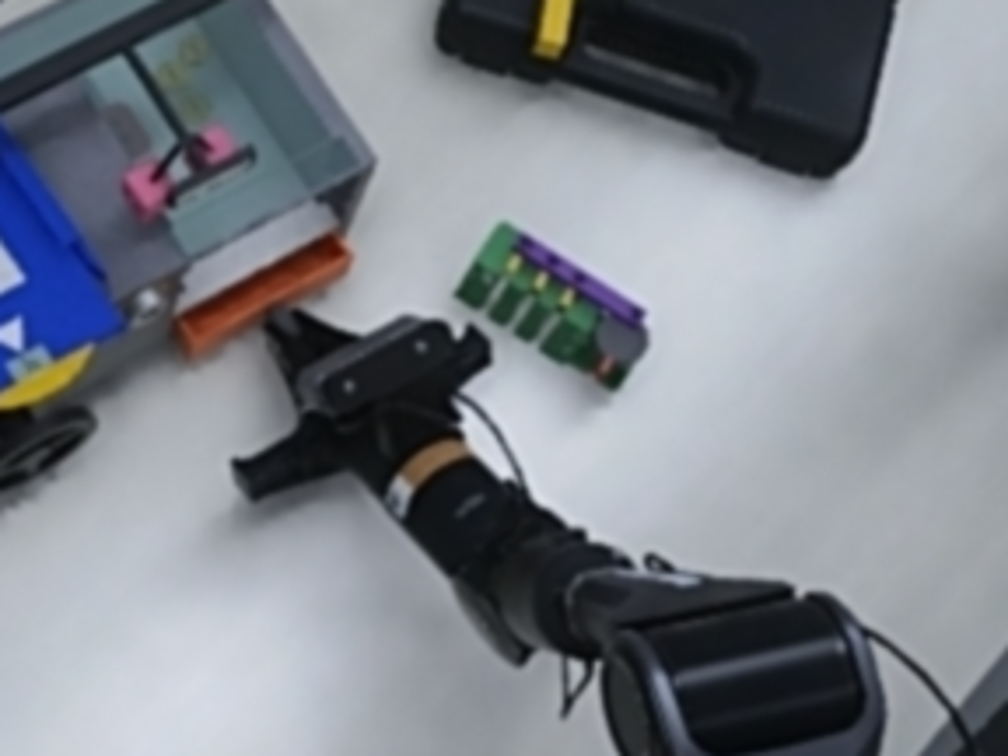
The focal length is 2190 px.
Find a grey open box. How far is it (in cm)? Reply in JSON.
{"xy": [162, 64], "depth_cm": 120.9}
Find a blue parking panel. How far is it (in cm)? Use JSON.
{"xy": [33, 292], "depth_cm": 112.7}
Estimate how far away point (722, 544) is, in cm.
128.4
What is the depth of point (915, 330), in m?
1.344
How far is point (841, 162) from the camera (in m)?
1.337
